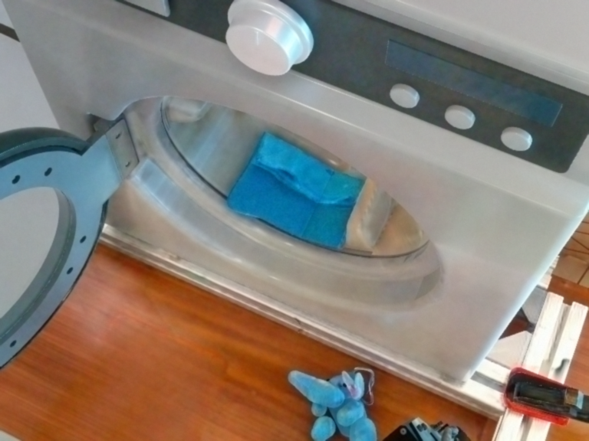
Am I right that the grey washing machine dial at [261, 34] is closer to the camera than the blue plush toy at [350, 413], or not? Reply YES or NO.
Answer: YES.
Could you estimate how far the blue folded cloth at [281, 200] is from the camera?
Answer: About 79.7 cm.
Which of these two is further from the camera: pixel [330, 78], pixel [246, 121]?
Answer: Pixel [246, 121].
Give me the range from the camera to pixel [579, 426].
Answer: About 82.7 cm.
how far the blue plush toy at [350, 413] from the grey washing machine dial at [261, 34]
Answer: About 41.8 cm.
